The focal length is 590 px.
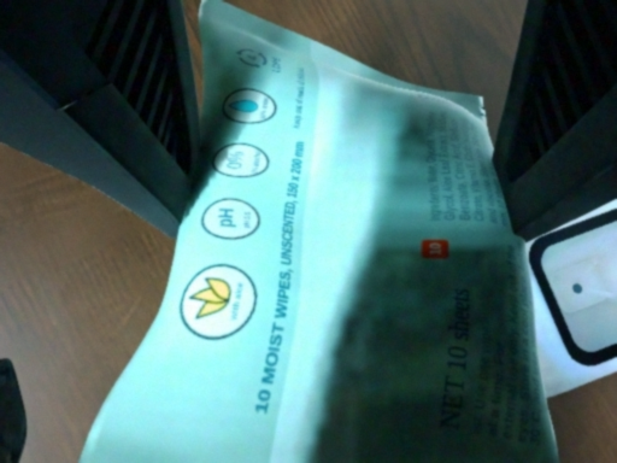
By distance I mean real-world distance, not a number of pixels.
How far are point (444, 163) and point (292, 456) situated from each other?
64 mm

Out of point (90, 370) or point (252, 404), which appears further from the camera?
point (90, 370)

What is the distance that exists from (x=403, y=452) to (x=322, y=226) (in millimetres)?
42

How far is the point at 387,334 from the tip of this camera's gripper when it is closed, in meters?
0.016

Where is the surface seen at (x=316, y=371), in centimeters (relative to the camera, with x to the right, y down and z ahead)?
(0.1, 2.2, 9.4)

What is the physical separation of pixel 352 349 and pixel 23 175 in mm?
259

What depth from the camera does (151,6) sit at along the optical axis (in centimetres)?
10.2

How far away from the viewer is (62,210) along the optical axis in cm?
30.2

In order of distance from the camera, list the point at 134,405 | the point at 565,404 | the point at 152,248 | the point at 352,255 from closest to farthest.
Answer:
1. the point at 134,405
2. the point at 352,255
3. the point at 152,248
4. the point at 565,404

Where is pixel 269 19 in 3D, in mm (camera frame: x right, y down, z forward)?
(-25, -136, 378)

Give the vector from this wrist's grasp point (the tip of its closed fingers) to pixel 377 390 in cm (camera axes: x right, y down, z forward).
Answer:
(0.9, -0.3, -0.2)

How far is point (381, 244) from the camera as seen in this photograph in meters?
0.108

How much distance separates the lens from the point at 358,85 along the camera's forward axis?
138mm

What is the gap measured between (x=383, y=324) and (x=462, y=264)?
0.060 feet

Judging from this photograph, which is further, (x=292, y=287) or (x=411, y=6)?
(x=411, y=6)

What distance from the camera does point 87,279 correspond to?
29.8 cm

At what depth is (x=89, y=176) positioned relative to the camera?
8.8 centimetres

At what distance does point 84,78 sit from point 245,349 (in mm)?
45

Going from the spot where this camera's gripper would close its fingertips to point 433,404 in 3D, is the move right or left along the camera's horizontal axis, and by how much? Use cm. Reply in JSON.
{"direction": "right", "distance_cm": 1.8}

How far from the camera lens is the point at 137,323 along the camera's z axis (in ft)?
0.986

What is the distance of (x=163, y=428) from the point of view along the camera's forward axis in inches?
3.33

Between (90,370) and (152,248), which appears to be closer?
(90,370)

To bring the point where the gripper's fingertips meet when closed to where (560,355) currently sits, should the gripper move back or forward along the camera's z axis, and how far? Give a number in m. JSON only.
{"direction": "forward", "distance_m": 0.217}

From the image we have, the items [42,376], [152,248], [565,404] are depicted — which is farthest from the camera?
[565,404]

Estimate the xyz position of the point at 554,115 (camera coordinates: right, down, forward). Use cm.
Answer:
(4.3, -2.0, 10.2)

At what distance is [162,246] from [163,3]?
0.736 ft

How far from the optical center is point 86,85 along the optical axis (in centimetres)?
7.4
